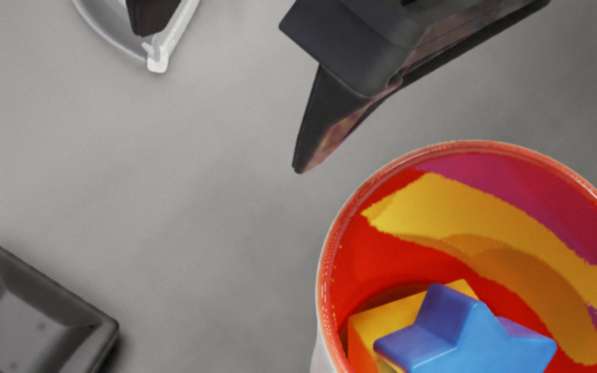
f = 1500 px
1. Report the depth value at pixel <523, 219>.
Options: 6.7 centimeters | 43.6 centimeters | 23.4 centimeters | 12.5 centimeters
43.6 centimeters
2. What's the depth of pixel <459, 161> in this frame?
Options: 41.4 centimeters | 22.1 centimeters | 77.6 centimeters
41.4 centimeters
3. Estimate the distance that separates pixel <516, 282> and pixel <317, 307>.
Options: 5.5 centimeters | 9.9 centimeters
9.9 centimeters
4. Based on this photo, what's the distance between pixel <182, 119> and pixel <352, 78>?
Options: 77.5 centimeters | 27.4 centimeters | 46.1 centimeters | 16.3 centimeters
27.4 centimeters
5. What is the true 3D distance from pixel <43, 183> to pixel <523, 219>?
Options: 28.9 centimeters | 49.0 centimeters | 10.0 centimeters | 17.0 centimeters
17.0 centimeters
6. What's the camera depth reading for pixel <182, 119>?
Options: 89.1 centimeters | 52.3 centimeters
52.3 centimeters
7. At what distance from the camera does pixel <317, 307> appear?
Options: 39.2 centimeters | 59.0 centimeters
39.2 centimeters
